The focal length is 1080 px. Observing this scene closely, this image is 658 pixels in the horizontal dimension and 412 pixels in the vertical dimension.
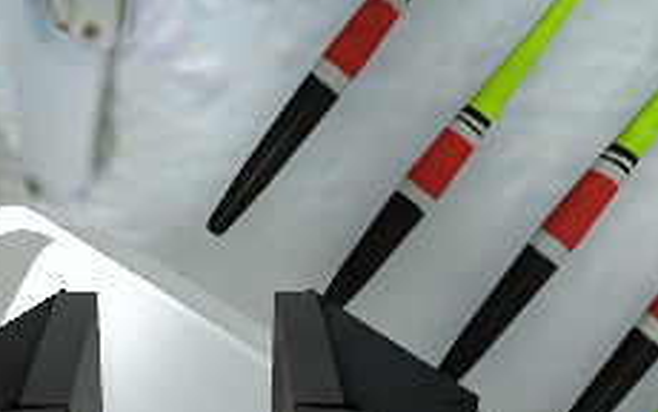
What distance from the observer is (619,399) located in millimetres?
270

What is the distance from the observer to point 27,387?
0.128 metres

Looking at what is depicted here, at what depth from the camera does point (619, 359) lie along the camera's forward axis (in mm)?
270

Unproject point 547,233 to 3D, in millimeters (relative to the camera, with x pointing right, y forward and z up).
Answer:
(52, 266, -7)

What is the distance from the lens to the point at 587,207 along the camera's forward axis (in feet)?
0.871

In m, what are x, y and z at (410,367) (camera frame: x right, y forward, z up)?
(0.010, 0.140, -0.021)

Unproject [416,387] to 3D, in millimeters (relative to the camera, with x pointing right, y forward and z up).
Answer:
(11, 134, -23)

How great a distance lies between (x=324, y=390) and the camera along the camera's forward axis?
13.1 centimetres

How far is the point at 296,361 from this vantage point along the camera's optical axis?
0.455 ft

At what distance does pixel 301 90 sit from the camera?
0.846ft

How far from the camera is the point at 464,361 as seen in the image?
0.265m

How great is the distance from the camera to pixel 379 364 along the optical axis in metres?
0.140
